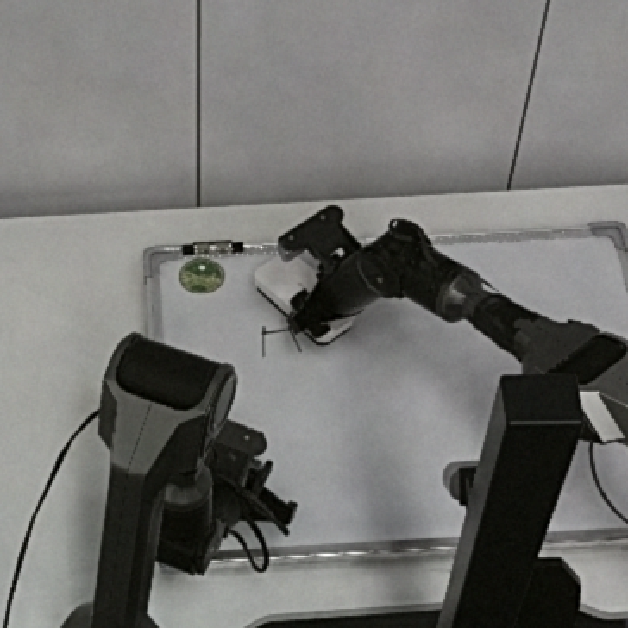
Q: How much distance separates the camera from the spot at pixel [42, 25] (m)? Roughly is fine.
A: 1.7
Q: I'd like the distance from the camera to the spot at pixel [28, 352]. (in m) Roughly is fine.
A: 1.7
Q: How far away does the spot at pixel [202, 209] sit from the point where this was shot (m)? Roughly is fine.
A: 1.9
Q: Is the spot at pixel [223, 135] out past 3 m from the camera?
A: nope
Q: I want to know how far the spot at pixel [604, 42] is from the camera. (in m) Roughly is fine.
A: 1.8
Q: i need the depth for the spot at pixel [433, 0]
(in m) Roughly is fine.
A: 1.7
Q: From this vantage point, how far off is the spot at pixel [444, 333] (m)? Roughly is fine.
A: 1.8
